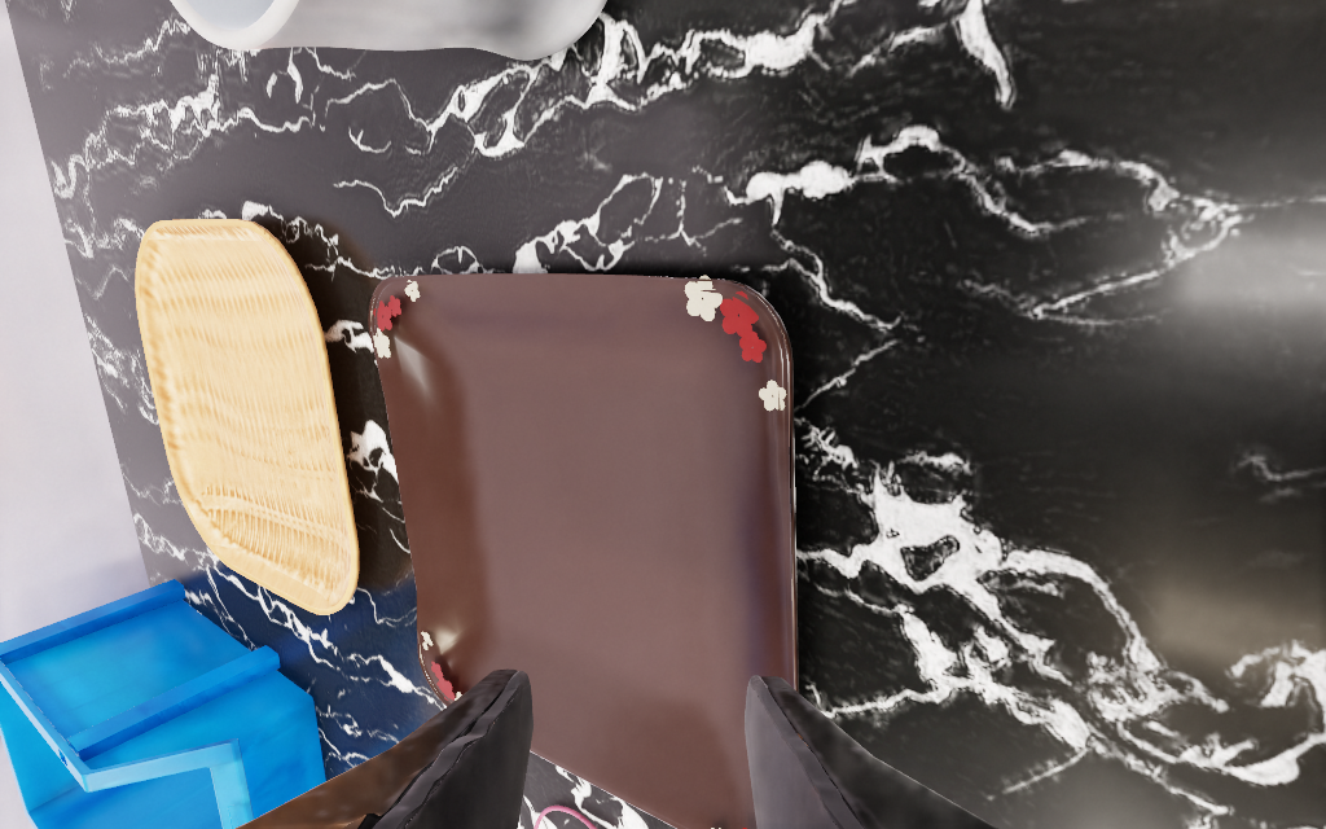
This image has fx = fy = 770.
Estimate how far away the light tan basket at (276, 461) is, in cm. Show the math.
Real span: about 20.1 cm
Opposite edges: (209, 219), (284, 598)
Span in pixels = sqrt((284 - 209)^2 + (598 - 219)^2) = 386 px
Distance = focal length * real span / span in pixels = 770 * 20.1 / 386 = 40.1 cm
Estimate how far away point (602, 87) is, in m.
0.229
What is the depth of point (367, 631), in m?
0.405
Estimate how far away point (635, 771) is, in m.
0.275
